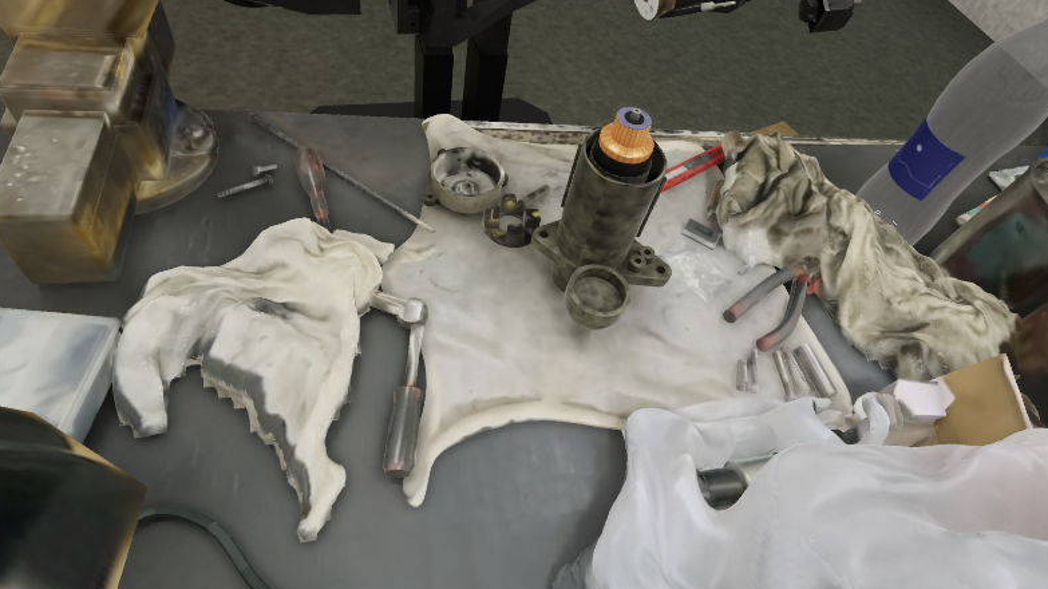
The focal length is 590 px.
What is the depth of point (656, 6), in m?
0.437
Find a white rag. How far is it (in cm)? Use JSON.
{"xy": [280, 291], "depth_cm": 44.0}
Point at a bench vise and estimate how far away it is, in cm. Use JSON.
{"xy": [79, 193], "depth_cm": 40.0}
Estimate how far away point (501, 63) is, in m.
1.023
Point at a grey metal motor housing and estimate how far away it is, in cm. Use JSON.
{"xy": [588, 255], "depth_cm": 47.0}
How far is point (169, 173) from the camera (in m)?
0.515
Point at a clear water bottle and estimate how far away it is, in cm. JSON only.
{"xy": [948, 146], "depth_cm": 53.3}
